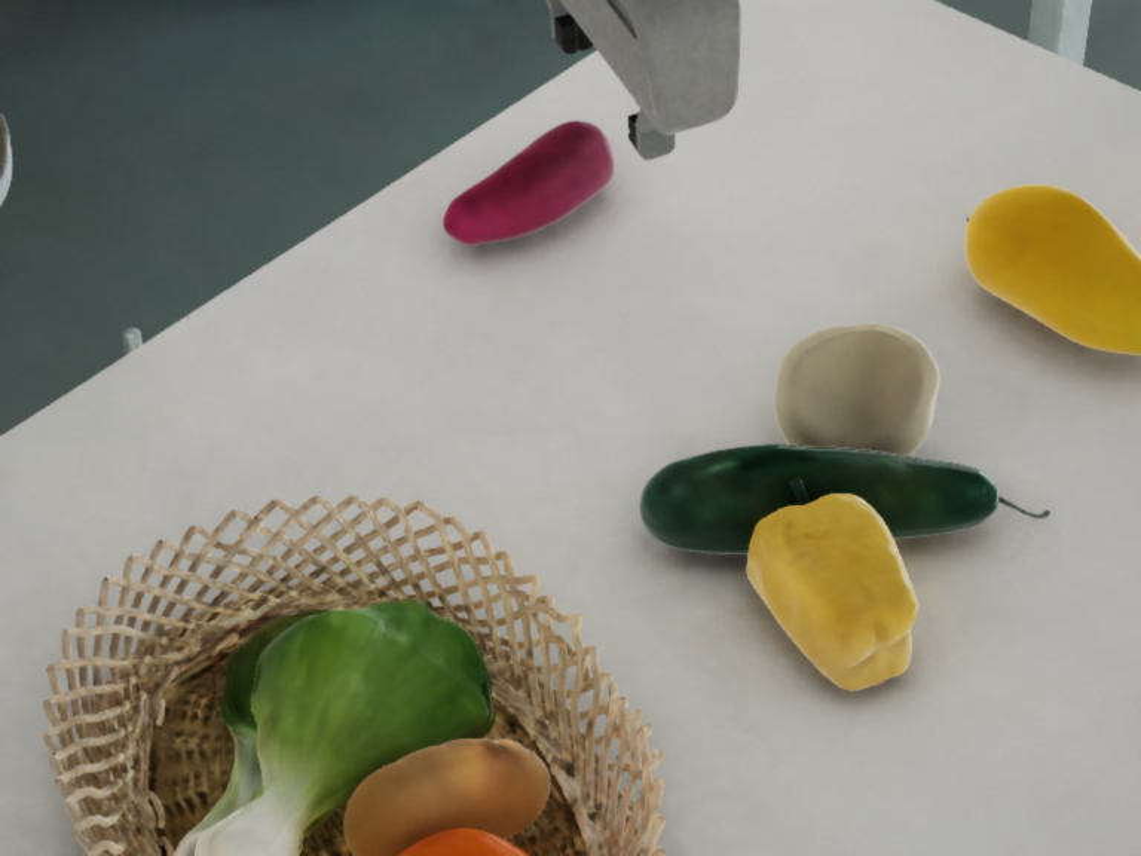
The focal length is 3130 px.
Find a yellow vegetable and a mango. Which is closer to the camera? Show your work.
Yellow vegetable: pixel (817, 561), depth ~ 141.7 cm
Mango: pixel (1037, 240), depth ~ 159.7 cm
Comparison: 141.7 < 159.7
Closer: yellow vegetable
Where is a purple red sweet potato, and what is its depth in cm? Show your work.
Pixel: (562, 167)
Endpoints: (462, 242), (607, 136)
Size in the image = sqrt((607 - 462)**2 + (242 - 136)**2) = 180 px
Real size ~ 10.2 cm
Distance from the camera = focal length * real size / size in the image = 3130 * 10.2 / 180 = 177.4 cm
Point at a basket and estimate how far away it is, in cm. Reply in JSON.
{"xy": [150, 769], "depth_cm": 136.9}
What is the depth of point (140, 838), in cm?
132.3
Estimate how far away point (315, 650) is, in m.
1.357
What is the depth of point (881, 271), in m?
1.666
